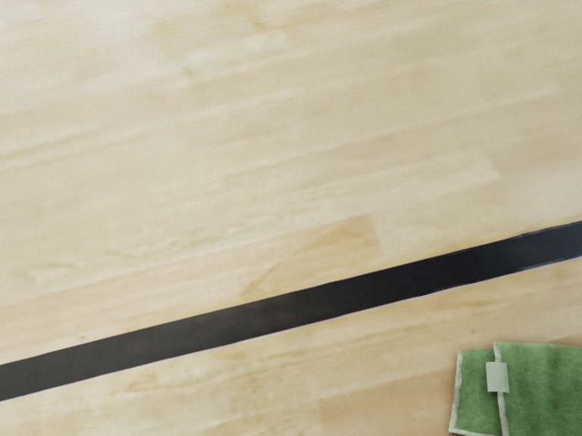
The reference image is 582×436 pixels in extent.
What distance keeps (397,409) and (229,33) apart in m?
0.72

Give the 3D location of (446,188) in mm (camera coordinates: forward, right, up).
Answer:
(522, 165, 32)

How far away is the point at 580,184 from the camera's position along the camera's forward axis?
492 millimetres

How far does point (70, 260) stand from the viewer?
54.9 cm

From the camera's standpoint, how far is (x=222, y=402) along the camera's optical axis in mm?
401

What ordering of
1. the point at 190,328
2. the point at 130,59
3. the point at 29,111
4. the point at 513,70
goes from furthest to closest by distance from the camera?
the point at 130,59
the point at 29,111
the point at 513,70
the point at 190,328

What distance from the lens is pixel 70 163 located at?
68.6cm

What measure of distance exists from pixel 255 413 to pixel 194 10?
84.2cm

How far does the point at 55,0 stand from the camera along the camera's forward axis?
1.19 m

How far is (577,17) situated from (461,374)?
59.8cm

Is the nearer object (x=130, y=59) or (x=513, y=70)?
(x=513, y=70)

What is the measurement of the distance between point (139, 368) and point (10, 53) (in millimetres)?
859

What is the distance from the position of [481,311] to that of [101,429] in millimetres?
330

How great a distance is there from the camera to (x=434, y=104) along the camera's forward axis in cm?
62.7

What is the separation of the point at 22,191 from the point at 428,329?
1.807 feet

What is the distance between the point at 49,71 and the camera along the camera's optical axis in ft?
2.99

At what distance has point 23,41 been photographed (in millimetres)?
1042

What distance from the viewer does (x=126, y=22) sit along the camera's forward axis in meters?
1.01

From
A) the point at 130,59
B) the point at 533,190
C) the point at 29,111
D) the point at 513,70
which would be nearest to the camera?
the point at 533,190

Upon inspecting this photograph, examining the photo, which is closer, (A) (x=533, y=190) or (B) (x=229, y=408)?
(B) (x=229, y=408)

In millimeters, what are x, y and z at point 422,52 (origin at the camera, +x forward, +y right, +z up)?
(720, 192, 242)

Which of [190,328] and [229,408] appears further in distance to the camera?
[190,328]

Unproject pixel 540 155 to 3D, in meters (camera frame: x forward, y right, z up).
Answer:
(0.530, 0.269, 0.067)
